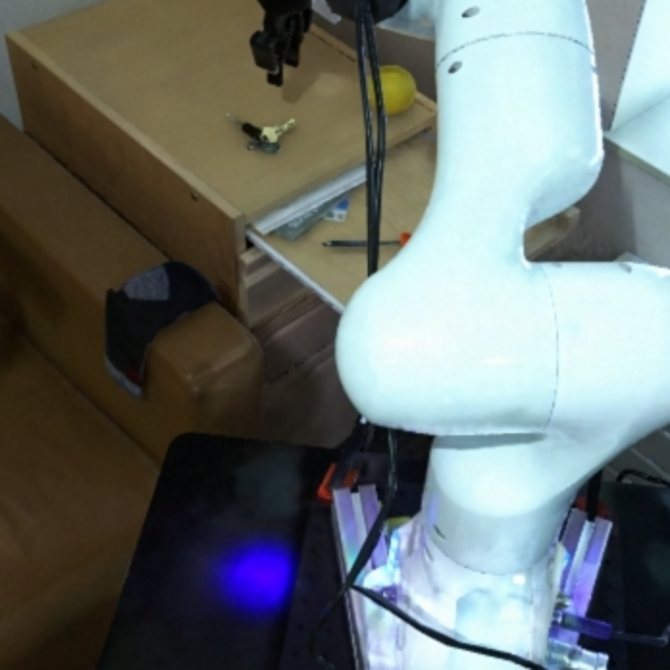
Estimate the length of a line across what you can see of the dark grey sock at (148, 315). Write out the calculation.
Real size ≈ 15.6 cm
Edge pixels: (106, 363), (193, 267)
Size in the image = √((193 - 106)² + (363 - 267)²) = 130 px
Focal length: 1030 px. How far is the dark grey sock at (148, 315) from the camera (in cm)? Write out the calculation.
Depth = focal length · real size / size in the image = 1030 · 15.6 / 130 = 123.6 cm
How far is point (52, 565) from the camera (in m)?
1.24
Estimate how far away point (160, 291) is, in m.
1.21
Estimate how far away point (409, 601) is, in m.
0.80
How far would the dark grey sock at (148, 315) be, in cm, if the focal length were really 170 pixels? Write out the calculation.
Depth = focal length · real size / size in the image = 170 · 15.6 / 130 = 20.4 cm
